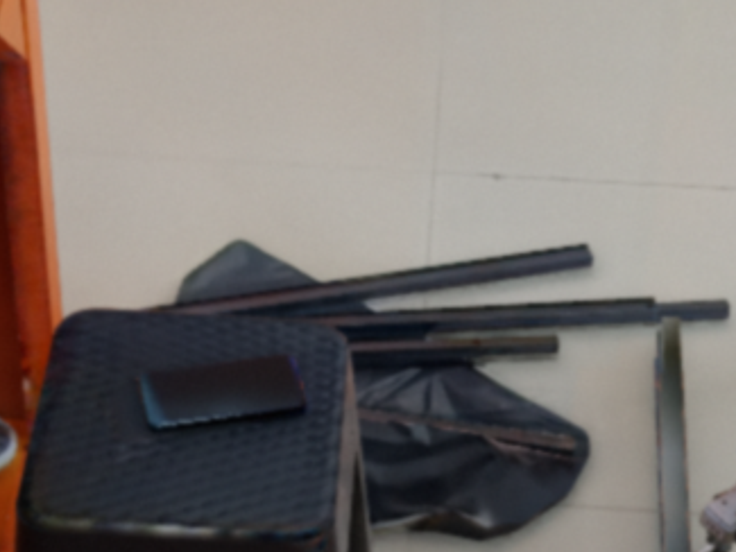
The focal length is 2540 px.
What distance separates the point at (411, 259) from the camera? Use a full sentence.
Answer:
Along the camera's viewing axis, the point at (411, 259) is 323 centimeters out.
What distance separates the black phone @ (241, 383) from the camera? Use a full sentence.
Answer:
Along the camera's viewing axis, the black phone @ (241, 383) is 230 centimeters out.
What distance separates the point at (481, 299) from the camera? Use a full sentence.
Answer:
Along the camera's viewing axis, the point at (481, 299) is 317 centimeters out.
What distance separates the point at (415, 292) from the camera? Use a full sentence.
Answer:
Along the camera's viewing axis, the point at (415, 292) is 317 centimeters out.
